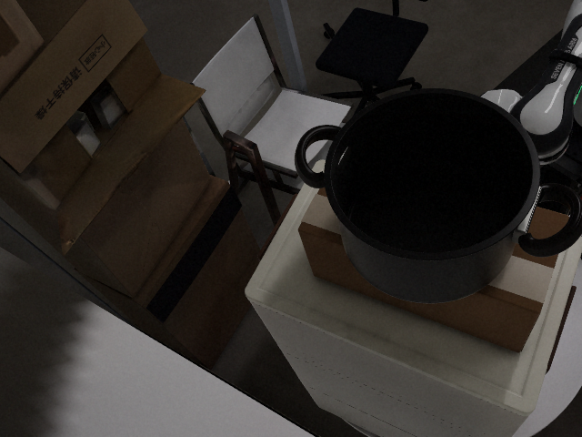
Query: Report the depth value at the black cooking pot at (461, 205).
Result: 2.5 ft.
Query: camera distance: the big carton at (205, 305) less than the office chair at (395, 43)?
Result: Yes.
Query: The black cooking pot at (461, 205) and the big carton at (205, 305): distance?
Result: 5.4 ft.
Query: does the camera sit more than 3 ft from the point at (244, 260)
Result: Yes.
